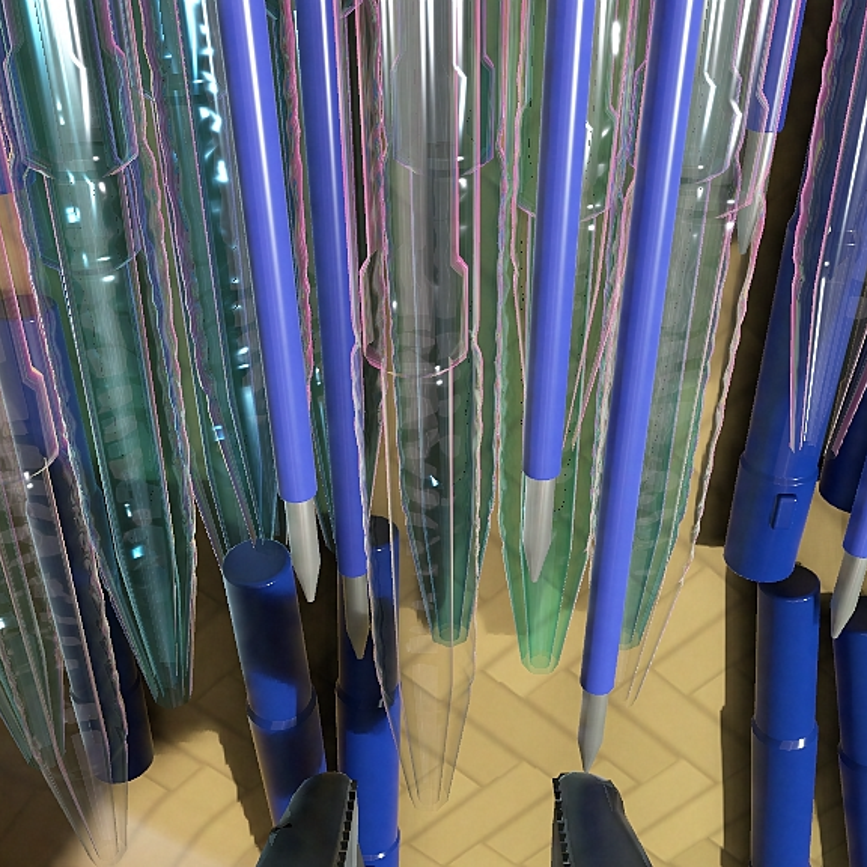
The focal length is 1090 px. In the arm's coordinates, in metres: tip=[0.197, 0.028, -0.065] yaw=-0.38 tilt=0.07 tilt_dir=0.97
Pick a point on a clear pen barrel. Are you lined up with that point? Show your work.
Clear pen barrel: at (116, 452)
Going straight down, the gripper lands at: (454, 744)
Error right in the image: about -0.027 m
Error up in the image: about 0.033 m
Image right, in the arm's axes = (cos(yaw), sin(yaw)) = (cos(-0.38), sin(-0.38)) = (0.929, -0.371)
Image up, in the arm's axes = (-sin(yaw), cos(yaw)) = (0.371, 0.929)
Move = error right * image right + error up * image up = -0.027 * (0.929, -0.371) + 0.033 * (0.371, 0.929) = (-0.013, 0.041) m
Target = tip + move = (0.197, 0.028) + (-0.013, 0.041) = (0.184, 0.069) m
Distance to move = sqrt((-0.013)^2 + 0.041^2) = 0.043 m
Lined up (within 0.02 m)? 0.043 >= 0.02, so no
